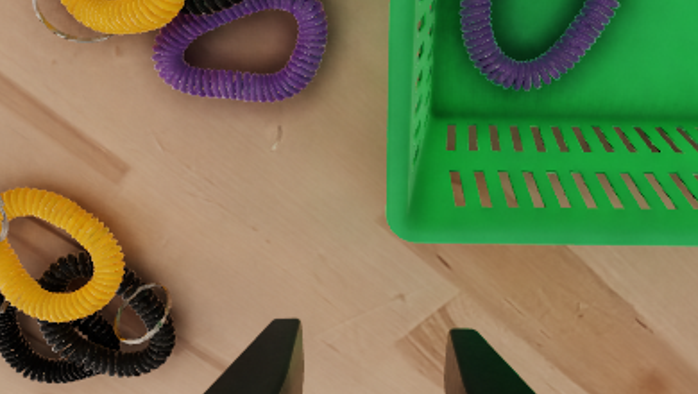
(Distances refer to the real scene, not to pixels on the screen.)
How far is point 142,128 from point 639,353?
22.7cm

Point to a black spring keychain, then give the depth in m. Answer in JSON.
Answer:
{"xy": [156, 316], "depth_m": 0.225}

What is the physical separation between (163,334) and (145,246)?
0.038 metres

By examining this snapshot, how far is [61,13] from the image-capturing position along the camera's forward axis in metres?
0.177

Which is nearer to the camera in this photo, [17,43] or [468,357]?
[468,357]

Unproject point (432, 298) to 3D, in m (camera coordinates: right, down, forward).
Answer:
(0.036, 0.042, 0.224)

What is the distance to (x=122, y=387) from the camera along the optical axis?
0.259 m

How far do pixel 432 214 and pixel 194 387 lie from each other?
0.169 meters

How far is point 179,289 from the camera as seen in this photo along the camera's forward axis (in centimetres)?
22.9

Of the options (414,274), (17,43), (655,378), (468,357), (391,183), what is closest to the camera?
(468,357)

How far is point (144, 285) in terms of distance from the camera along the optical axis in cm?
22.0

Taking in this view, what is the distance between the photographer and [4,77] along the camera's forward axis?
0.189 metres

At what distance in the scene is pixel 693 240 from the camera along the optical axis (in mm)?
136

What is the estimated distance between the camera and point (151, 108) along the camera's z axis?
7.53 inches

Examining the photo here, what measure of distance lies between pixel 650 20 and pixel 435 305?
5.29 inches

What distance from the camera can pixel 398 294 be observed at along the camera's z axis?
0.737 ft

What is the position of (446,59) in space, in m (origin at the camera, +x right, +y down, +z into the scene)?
(0.033, -0.046, 0.174)
